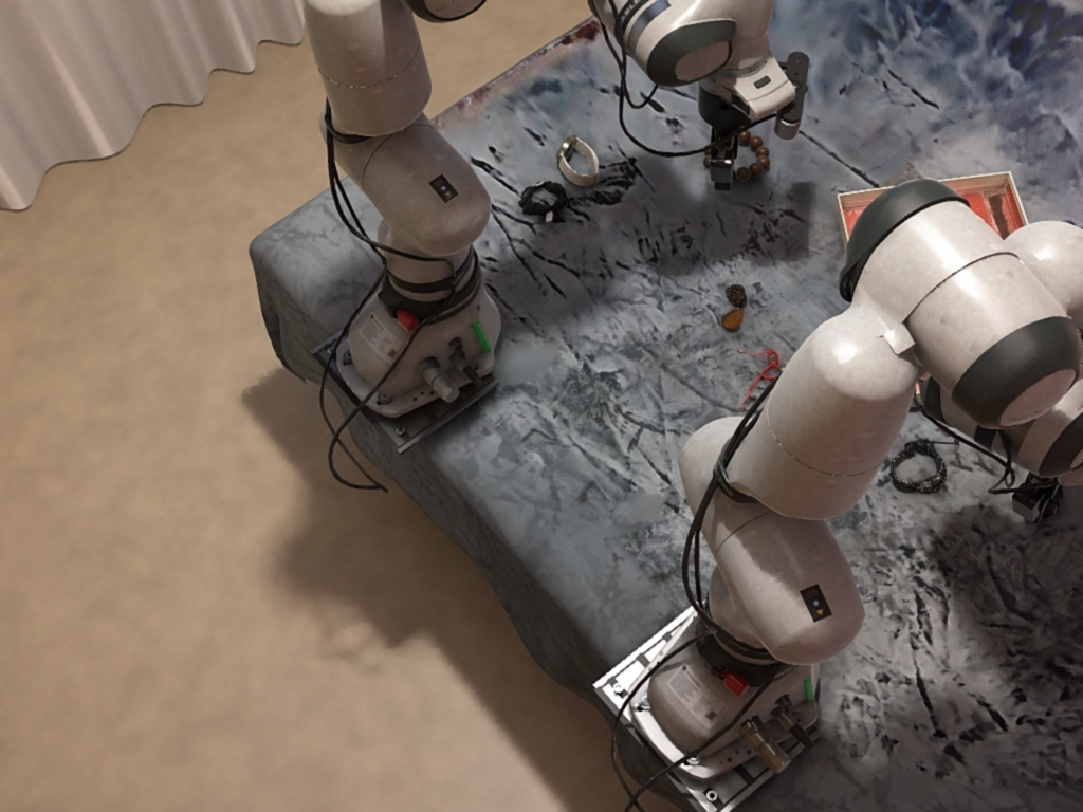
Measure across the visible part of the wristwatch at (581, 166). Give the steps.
Actual size ≈ 7.2 cm
Endpoints: (561, 146), (597, 181)
Apparent size = √((597 - 561)² + (181 - 146)²) = 50 px
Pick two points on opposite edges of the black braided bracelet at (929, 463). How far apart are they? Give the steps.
Actual size ≈ 6.0 cm
Endpoints: (900, 451), (946, 470)
Apparent size = √((946 - 900)² + (470 - 451)²) = 50 px
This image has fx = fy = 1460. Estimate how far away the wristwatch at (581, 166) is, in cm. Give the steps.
Depth = focal length × actual size / apparent size = 1460 × 7.2 / 50 = 210.2 cm
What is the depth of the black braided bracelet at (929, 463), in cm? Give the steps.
Depth = focal length × actual size / apparent size = 1460 × 6.0 / 50 = 175.2 cm
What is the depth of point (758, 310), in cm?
196.4
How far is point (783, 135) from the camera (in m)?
1.774
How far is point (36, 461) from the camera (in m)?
2.543
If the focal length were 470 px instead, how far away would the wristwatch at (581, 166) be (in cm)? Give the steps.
Depth = focal length × actual size / apparent size = 470 × 7.2 / 50 = 67.7 cm
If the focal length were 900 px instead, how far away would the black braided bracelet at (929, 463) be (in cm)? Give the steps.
Depth = focal length × actual size / apparent size = 900 × 6.0 / 50 = 108.0 cm
